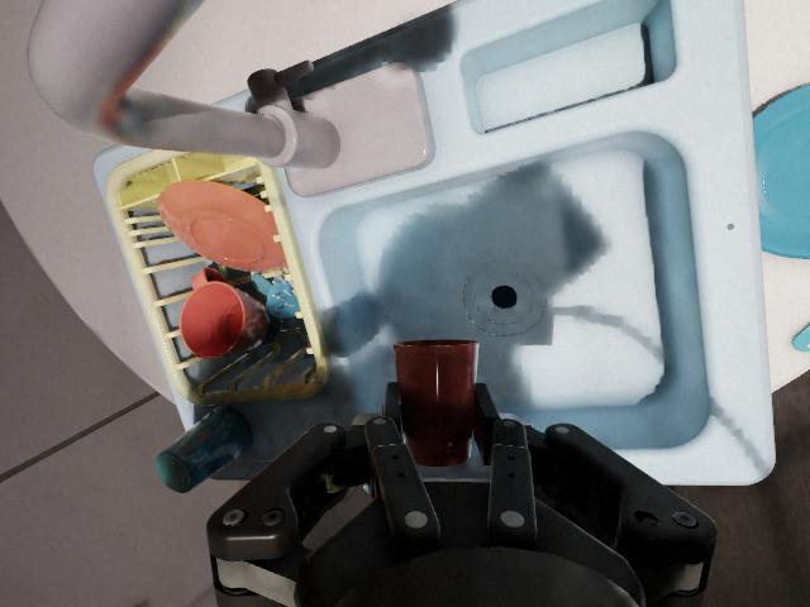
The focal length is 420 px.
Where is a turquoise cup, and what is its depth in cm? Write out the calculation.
Location: (219, 441)
Edges: (188, 430), (220, 470)
Size in pixels = sqrt((220 - 188)^2 + (470 - 430)^2) = 51 px
Actual size ≈ 3.6 cm
Distance = focal length * actual size / size in pixels = 420 * 3.6 / 51 = 29.6 cm
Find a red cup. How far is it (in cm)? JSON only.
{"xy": [442, 385], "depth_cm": 18.2}
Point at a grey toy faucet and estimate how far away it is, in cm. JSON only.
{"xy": [366, 110], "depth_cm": 21.5}
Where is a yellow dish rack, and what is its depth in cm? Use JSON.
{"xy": [133, 185], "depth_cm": 30.6}
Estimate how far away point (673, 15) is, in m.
0.18
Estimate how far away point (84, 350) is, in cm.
81.1
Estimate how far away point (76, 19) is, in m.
0.07
